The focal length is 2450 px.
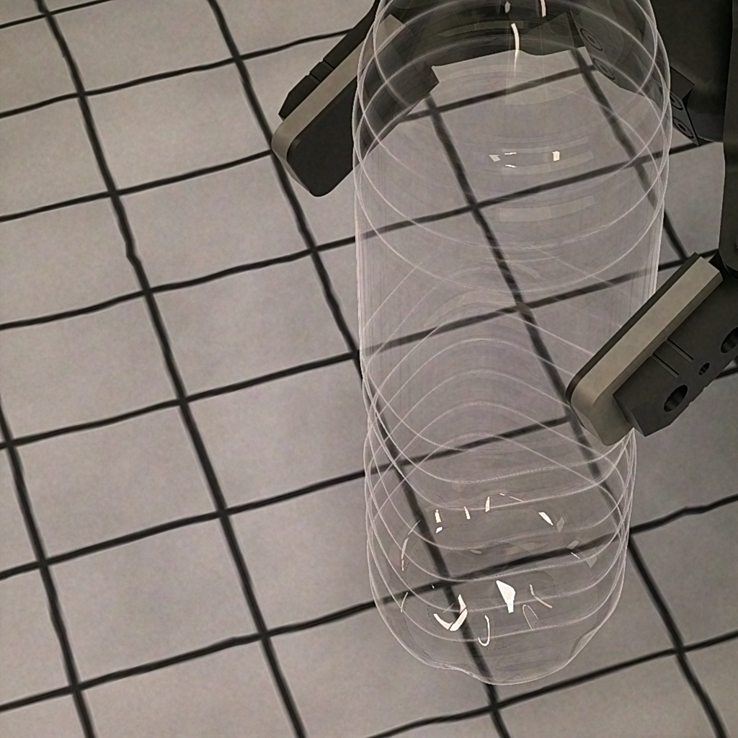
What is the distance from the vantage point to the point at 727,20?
49.0cm

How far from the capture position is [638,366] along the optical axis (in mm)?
469

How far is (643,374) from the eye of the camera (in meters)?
0.469

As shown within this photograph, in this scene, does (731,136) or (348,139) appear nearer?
(731,136)

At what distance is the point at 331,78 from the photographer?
51.3cm

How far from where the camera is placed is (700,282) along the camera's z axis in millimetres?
468

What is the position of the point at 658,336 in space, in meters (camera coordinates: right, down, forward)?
(0.055, -0.006, 0.467)

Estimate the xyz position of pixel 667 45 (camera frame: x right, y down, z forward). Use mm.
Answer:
(60, -65, 492)

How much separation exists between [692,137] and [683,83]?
0.019 metres

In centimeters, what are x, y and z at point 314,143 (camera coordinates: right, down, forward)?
(-1.1, -4.7, 51.3)

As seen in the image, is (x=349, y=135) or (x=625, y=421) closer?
(x=625, y=421)

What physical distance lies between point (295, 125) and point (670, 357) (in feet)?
0.319

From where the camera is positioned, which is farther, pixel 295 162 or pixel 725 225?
pixel 295 162

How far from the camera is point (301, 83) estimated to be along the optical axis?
1.704ft

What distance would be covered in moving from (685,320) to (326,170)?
93mm

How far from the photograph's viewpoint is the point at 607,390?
0.467 meters

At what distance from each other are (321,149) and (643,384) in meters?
0.093

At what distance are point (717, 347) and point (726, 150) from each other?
0.038m

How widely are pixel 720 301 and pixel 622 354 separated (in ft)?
0.071

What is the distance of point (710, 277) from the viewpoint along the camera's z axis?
0.468m

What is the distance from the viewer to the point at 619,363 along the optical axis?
467 millimetres
